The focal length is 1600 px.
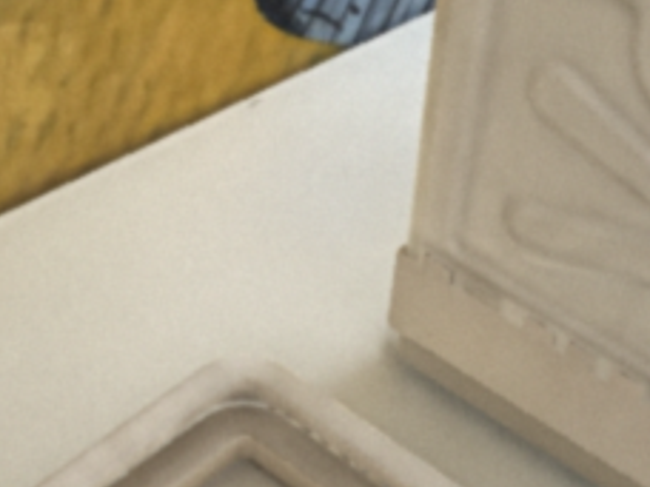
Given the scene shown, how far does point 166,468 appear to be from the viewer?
0.724m

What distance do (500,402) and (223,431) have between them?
0.136 metres

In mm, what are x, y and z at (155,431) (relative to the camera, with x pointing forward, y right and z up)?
(697, -73, -81)

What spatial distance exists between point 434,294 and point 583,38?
7.07 inches

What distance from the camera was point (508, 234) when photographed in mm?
714

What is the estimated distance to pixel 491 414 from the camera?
782mm

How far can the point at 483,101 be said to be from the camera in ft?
2.258

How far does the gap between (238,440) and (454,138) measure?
17.2 centimetres

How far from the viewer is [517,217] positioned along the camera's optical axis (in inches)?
27.72

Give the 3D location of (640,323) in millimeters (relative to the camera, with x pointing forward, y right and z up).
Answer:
(689, 137, -35)

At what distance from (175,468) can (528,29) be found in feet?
0.828

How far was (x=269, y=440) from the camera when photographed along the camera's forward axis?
74.1 cm

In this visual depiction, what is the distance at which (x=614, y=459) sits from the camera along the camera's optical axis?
2.419 feet

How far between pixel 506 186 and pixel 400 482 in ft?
0.453

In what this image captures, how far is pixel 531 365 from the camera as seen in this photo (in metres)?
0.745

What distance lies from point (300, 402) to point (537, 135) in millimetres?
160

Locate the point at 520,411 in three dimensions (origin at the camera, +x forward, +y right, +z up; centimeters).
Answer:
(76.6, 9.4, -8.1)

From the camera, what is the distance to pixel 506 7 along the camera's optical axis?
653 millimetres
